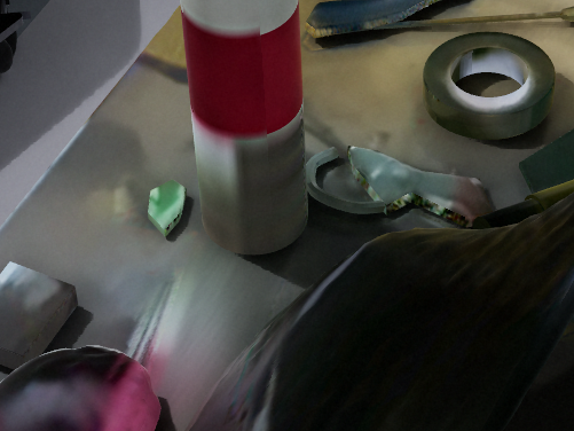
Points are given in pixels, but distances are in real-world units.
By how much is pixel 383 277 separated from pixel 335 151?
0.640 feet

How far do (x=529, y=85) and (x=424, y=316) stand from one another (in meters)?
0.280

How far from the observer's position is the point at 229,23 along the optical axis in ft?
2.901

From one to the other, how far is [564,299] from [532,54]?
0.376 meters

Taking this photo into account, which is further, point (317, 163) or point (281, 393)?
point (317, 163)

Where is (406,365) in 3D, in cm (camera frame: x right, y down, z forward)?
(4.5, 5.7, 77.5)

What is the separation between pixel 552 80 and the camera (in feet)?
3.431

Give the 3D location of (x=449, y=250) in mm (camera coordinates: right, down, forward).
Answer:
(66, 14, 830)

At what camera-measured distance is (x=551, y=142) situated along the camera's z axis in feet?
3.391

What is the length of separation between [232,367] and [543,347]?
262 mm

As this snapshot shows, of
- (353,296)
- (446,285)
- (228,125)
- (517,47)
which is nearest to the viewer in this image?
(446,285)

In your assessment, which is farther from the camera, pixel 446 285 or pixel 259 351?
pixel 259 351

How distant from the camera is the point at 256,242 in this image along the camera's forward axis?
3.242 ft

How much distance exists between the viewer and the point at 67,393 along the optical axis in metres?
0.906

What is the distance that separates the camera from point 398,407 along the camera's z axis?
757mm

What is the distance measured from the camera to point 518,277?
0.752 m

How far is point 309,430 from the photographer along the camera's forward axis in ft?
2.639

